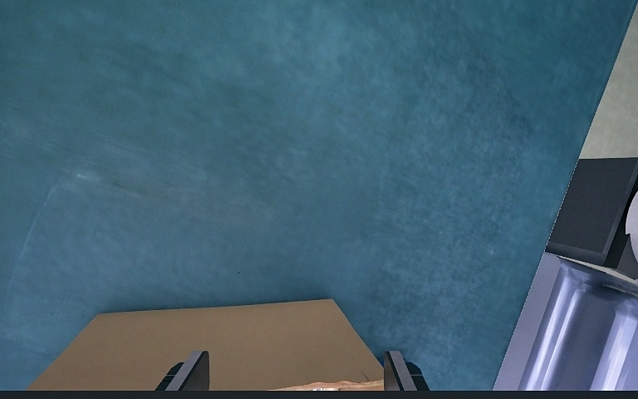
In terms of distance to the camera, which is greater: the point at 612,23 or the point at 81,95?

the point at 612,23

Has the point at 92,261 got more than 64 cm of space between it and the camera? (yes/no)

no

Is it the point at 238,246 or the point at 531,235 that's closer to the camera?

the point at 238,246

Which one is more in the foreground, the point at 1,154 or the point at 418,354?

the point at 1,154

